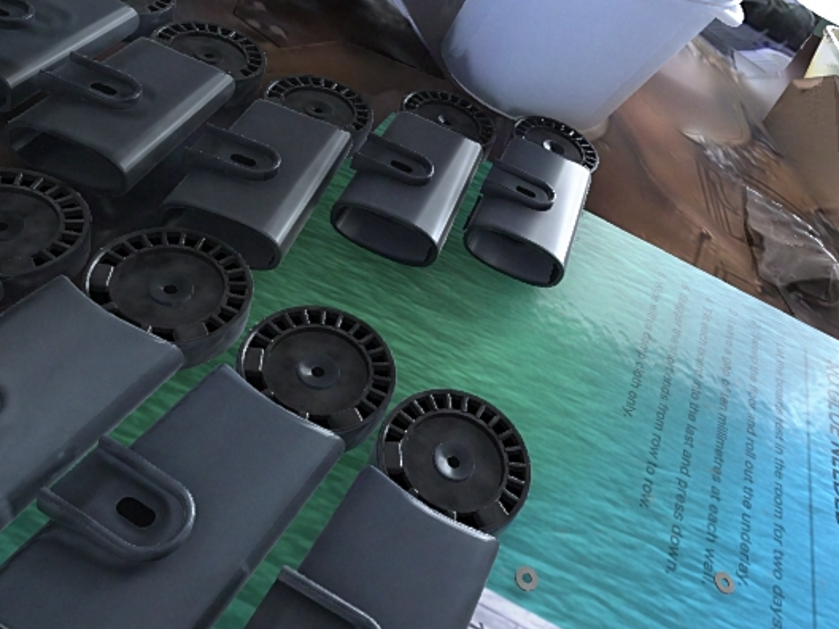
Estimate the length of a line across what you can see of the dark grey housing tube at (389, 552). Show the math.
Actual span ~ 5.7 cm
Edges: (332, 514), (474, 608)
Span in the image = sqrt((474 - 332)**2 + (608 - 514)**2) = 170 px
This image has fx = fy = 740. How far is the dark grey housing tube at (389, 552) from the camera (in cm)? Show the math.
Depth = focal length * actual span / span in the image = 740 * 5.7 / 170 = 24.8 cm
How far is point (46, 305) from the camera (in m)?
0.267
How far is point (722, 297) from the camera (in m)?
0.482
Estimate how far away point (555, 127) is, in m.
0.533
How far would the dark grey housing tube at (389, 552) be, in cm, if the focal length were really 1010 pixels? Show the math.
Depth = focal length * actual span / span in the image = 1010 * 5.7 / 170 = 33.9 cm
